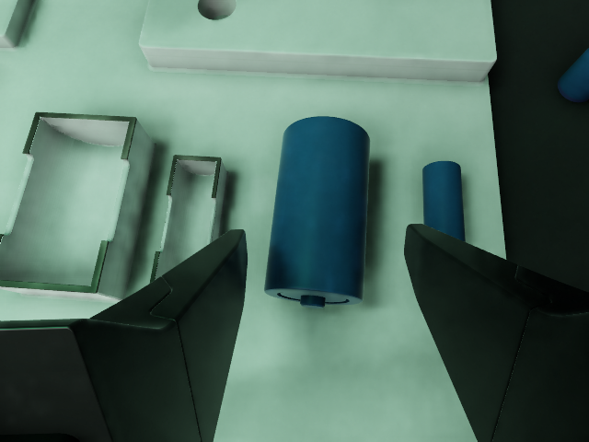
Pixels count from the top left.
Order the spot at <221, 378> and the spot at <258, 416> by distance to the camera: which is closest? The spot at <221, 378> is the nearer one.
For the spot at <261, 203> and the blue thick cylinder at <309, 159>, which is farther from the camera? The spot at <261, 203> is further.
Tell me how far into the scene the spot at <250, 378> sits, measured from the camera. Somewhere near 13.6 centimetres.
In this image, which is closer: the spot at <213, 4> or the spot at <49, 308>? The spot at <49, 308>.
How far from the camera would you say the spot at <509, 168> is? Around 16.6 centimetres.
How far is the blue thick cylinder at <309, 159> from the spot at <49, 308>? Around 11.1 centimetres.
